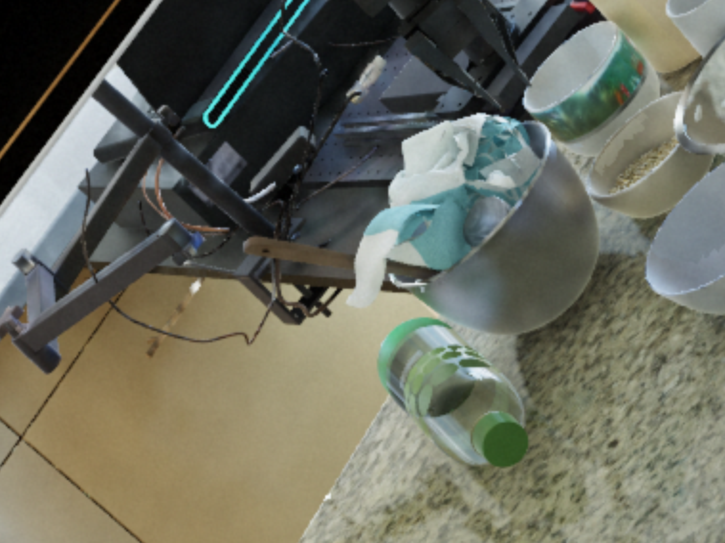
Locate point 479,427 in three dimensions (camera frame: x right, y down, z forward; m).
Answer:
(0.097, 0.130, 2.136)

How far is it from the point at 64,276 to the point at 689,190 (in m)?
0.898

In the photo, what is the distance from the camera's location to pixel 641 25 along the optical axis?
97.27 inches

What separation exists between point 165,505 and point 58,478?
0.588ft

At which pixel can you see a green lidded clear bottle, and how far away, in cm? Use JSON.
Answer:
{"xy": [439, 390], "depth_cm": 218.3}

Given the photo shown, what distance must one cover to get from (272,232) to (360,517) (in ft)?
2.701

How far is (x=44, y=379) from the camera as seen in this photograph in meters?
3.682

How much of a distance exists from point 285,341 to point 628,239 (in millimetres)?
1651

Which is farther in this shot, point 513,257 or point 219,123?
point 219,123

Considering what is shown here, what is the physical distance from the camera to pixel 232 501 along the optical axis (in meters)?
3.832

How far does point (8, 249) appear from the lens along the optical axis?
374.2 cm

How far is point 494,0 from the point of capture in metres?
3.119

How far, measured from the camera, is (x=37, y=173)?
3.924m

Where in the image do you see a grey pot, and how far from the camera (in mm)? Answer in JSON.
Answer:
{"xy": [509, 266], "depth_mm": 2234}

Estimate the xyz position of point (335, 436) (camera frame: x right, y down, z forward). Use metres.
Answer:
(-0.041, 0.255, 3.955)

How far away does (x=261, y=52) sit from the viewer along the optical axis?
3.329 meters

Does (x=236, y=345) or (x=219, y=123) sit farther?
(x=236, y=345)

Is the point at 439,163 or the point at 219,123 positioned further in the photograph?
the point at 219,123

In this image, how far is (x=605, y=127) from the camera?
95.44 inches
